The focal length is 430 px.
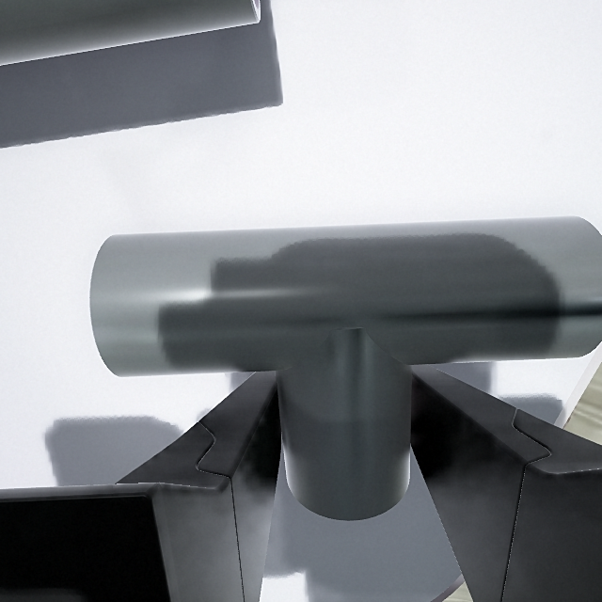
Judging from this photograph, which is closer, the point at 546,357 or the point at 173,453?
the point at 173,453

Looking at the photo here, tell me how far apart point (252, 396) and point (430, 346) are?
0.036 meters

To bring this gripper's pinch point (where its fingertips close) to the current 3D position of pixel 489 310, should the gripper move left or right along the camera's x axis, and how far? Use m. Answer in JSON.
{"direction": "right", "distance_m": 0.025}

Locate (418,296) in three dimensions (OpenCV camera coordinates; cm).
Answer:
(2.1, -0.1, 7.6)

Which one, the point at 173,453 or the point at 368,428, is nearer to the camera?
the point at 173,453

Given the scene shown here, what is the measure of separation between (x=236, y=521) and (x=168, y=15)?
0.253 feet

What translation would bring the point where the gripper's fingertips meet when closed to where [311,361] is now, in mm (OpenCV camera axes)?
(-6, -9, -30)

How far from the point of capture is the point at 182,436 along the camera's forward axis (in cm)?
6.9

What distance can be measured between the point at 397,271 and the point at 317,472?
4.6cm

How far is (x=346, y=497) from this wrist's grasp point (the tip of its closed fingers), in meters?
0.029

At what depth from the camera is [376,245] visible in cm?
7.9

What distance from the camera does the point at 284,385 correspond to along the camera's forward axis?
0.290 feet

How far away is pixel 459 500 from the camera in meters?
0.078

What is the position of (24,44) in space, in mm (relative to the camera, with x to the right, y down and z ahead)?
(-45, -42, 70)

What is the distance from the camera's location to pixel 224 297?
0.248 feet

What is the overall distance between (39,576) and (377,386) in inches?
2.31

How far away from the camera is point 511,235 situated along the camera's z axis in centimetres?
7.9

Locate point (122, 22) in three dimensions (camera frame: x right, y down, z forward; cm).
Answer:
(-2.8, -4.4, 6.8)

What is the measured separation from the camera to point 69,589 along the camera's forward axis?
38 millimetres

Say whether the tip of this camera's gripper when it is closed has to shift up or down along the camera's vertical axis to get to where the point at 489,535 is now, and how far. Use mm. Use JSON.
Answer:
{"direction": "down", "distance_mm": 17}

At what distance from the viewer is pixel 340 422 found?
0.275 ft

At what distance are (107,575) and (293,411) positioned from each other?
0.054 meters

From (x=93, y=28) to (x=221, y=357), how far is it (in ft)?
0.190

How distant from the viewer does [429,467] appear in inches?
3.54
